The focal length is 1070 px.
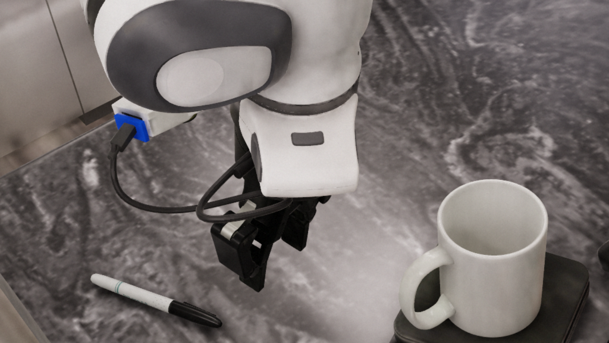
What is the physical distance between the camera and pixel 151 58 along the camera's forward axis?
1.997 feet

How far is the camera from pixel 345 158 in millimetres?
694

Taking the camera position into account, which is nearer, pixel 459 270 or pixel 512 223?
pixel 459 270

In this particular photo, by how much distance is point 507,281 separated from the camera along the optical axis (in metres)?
0.784

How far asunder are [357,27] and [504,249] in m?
0.286

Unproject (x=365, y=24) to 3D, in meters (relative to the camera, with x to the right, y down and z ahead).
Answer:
(0.039, -0.093, 0.675)

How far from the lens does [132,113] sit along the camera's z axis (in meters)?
0.741

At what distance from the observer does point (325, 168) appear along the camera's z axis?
0.688 m

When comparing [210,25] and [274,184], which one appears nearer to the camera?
[210,25]

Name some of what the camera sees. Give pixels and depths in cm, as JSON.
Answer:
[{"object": "white mug", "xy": [484, 260], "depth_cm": 76.9}, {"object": "marker", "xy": [101, 279], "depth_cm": 94.7}]

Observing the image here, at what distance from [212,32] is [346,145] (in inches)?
5.34

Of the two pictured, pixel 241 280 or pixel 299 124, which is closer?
pixel 299 124

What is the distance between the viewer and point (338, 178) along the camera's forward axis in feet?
2.259

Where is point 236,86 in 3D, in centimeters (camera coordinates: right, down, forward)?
(-4.0, -5.1, 64.0)

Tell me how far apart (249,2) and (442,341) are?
1.139ft

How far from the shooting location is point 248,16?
2.023 ft

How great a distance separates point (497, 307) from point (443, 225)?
0.073 metres

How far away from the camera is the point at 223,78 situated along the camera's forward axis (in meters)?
0.632
